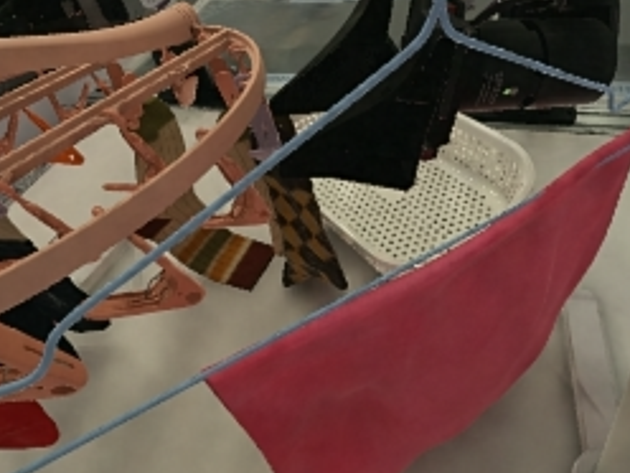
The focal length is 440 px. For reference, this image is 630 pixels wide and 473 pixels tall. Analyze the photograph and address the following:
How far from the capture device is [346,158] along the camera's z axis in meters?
0.255

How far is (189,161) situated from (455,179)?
0.511 metres

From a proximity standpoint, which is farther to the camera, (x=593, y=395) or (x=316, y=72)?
(x=593, y=395)

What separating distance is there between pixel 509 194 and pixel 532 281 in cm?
32.1

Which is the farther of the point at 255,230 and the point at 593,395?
the point at 255,230

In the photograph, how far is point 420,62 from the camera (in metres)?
0.192

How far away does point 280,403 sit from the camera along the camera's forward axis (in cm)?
21.8

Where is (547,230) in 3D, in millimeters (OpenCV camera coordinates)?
(136, -8, 252)

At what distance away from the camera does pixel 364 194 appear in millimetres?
652

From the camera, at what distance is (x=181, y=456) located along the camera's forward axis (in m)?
0.505

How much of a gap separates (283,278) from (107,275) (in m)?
0.266

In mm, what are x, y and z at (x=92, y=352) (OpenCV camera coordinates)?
(-271, 127, 601)

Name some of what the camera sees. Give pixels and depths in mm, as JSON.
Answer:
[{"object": "pinkish-red cloth", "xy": [351, 433], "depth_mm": 330}]

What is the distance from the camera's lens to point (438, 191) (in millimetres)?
623

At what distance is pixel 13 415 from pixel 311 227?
30.9cm

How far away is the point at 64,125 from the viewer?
0.814ft

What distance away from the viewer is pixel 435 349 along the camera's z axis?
0.273 metres

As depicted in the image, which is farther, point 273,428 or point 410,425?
point 410,425
